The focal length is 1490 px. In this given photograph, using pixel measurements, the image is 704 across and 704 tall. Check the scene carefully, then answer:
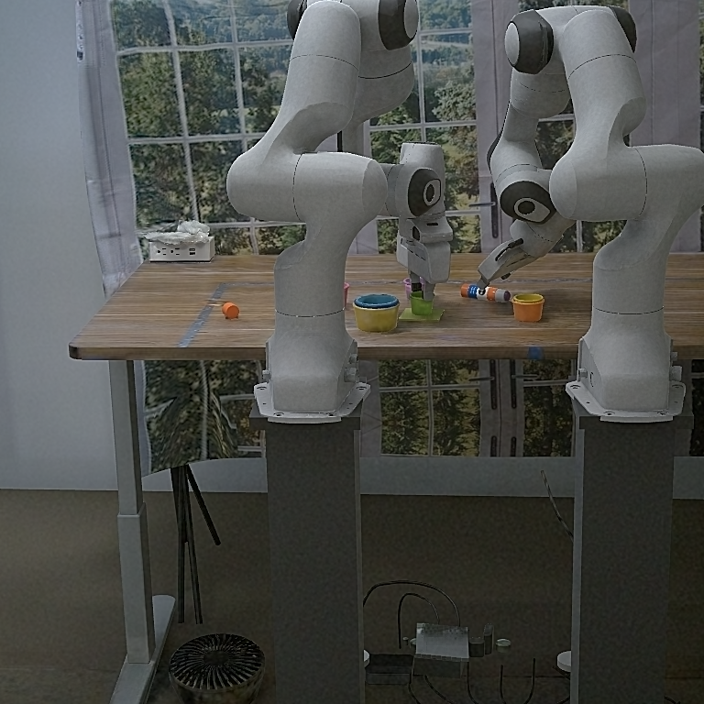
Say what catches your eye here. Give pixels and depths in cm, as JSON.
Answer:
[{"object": "orange container", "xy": [522, 314], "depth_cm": 280.2}, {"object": "yellow container", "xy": [382, 319], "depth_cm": 275.4}, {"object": "crumpled white material", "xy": [185, 228], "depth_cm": 334.5}, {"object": "dark ribbed cylinder", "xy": [213, 686], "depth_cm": 315.1}, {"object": "glue stick", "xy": [504, 294], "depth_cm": 293.7}]

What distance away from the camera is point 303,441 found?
235.1 centimetres

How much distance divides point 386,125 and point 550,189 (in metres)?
1.101

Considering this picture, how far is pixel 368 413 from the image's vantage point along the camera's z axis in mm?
3521

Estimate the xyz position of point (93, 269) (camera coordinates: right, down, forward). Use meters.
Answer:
(-0.728, -0.233, 4.184)

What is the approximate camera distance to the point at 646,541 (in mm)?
2367

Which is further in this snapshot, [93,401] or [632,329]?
[93,401]

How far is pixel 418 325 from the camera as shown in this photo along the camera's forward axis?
2807 millimetres

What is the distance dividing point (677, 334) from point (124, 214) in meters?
1.320

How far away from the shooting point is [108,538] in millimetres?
4040

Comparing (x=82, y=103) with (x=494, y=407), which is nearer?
(x=82, y=103)

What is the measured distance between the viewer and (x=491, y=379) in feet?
11.405

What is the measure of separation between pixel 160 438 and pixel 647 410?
1.539 meters

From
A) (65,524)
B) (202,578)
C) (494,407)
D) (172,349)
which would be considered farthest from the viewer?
(65,524)

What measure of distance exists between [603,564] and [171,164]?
4.849 feet

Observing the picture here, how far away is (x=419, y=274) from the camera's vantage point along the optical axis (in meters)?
2.808

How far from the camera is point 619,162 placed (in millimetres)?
2220

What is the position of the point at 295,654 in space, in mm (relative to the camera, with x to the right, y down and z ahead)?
(-93, 499, 2460)
